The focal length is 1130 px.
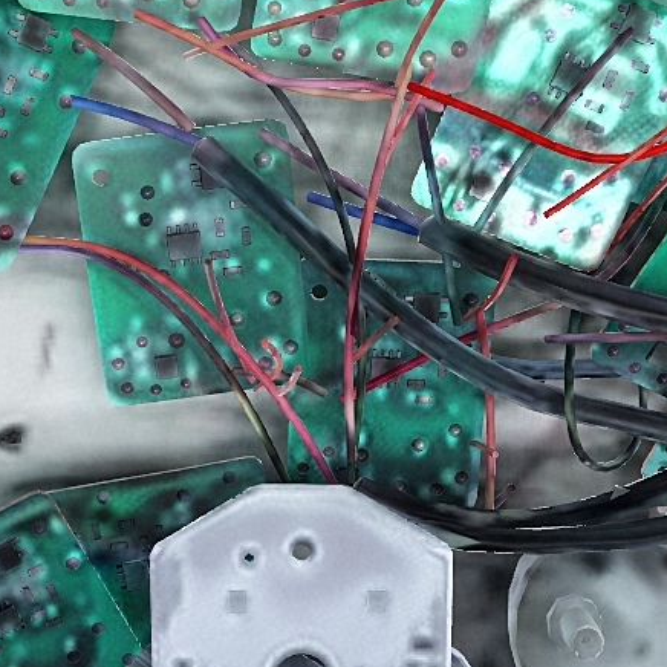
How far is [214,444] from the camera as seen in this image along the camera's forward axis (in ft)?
0.625

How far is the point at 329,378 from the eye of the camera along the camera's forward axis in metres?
0.178

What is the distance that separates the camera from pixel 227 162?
15.9cm

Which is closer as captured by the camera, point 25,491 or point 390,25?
point 390,25

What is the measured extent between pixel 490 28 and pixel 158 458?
0.286 ft

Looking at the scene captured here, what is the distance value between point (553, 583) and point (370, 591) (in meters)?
0.031

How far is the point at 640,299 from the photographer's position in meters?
0.154

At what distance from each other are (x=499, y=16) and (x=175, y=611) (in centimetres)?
9.9

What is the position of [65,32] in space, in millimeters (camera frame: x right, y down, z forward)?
(-39, -43, 164)

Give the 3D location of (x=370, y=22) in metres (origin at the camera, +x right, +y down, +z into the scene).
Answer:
(0.005, -0.043, 0.159)

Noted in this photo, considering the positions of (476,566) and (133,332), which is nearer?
(133,332)

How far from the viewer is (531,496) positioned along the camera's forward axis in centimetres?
19.7

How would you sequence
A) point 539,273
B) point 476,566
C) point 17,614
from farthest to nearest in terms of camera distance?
point 476,566, point 17,614, point 539,273

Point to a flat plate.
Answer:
(381, 606)

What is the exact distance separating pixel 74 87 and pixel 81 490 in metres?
0.065

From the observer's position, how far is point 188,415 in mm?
189

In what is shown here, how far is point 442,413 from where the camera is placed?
0.591 ft

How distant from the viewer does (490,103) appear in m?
0.164
